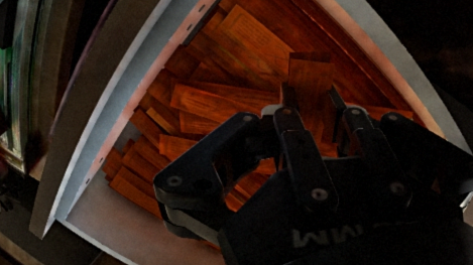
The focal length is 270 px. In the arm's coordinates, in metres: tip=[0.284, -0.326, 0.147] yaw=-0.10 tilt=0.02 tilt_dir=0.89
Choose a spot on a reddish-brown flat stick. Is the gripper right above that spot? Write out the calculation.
Reddish-brown flat stick: pixel (290, 24)
Where the gripper would land: (292, 66)
Offset right in the picture ≈ -0.002 m
Offset up in the picture ≈ 0.035 m
Picture right, in the arm's axes = (cos(yaw), sin(yaw)) = (cos(-0.10), sin(-0.10)) = (0.995, -0.100)
Picture up, in the arm's axes = (-sin(yaw), cos(yaw)) = (0.100, 0.995)
Move = offset right · picture right + offset up · picture up = -0.002 · (0.995, -0.100) + 0.035 · (0.100, 0.995) = (0.002, 0.035) m
New position = tip + move = (0.284, -0.326) + (0.002, 0.035) = (0.286, -0.291) m
Length of the move = √(0.002² + 0.035²) = 0.035 m
Lined up (within 0.02 m)? 0.035 ≥ 0.02, so no
